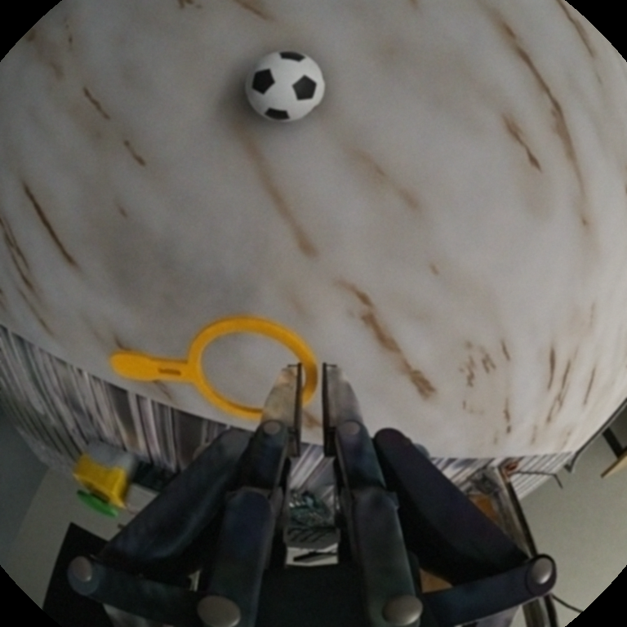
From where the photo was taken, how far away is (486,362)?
19.2cm

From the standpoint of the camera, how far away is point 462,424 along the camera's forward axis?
0.234m

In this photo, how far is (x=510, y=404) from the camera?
22.3cm

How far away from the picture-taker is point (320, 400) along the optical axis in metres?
0.209

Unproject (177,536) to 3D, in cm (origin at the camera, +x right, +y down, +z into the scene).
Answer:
(-3.4, 5.6, 4.7)

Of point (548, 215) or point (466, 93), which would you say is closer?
point (466, 93)

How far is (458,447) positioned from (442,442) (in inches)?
1.29

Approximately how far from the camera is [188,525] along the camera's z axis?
0.167 ft

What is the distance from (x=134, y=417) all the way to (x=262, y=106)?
0.296 meters

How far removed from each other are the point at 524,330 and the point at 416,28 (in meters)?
0.221

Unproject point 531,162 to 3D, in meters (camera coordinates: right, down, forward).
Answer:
(0.134, -0.093, 0.115)

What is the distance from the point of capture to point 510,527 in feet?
0.711

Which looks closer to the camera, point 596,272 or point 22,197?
point 22,197

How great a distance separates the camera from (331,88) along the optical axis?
10.5cm

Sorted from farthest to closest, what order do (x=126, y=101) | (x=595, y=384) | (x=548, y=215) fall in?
(x=595, y=384) → (x=548, y=215) → (x=126, y=101)

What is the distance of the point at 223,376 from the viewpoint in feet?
0.649

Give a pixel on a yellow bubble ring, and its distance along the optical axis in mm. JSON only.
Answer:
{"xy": [123, 362], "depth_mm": 119}

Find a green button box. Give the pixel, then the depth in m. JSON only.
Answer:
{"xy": [107, 473], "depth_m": 0.239}

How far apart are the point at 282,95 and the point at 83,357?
10.35 inches
